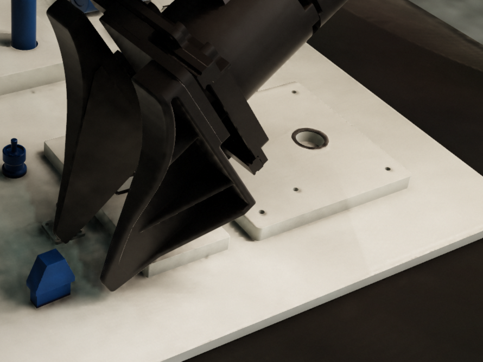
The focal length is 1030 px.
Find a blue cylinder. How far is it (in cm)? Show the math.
Pixel: (28, 25)
Edges: (11, 19), (36, 19)
Size in the image = 36 - 11 = 25 px
Actual size ≈ 1.5 cm
Distance = focal length · actual size / size in the image = 1030 · 1.5 / 25 = 61.8 cm
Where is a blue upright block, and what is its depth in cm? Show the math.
Pixel: (51, 274)
Edges: (27, 285), (70, 268)
Size in the image = √((70 - 27)² + (285 - 268)²) = 46 px
Actual size ≈ 2.2 cm
Distance = focal length · actual size / size in the image = 1030 · 2.2 / 46 = 49.3 cm
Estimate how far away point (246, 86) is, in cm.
46.5
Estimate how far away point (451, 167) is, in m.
0.617
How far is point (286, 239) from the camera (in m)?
0.547
